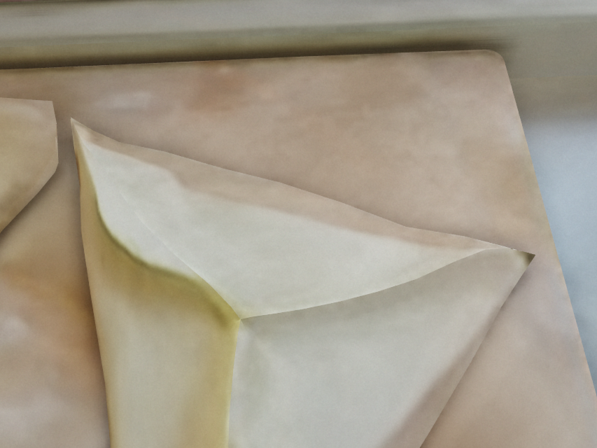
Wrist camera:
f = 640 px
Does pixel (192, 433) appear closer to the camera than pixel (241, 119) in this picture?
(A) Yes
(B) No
(A) Yes
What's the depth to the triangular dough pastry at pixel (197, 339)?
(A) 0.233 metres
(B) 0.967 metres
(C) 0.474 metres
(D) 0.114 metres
(D) 0.114 metres
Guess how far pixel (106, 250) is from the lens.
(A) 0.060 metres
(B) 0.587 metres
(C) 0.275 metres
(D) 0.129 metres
(D) 0.129 metres
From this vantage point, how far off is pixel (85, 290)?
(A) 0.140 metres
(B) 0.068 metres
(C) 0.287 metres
(A) 0.140 metres
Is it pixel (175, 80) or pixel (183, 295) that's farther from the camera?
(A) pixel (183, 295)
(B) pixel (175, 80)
(B) pixel (175, 80)
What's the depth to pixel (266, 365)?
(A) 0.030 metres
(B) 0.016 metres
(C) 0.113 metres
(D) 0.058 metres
(C) 0.113 metres
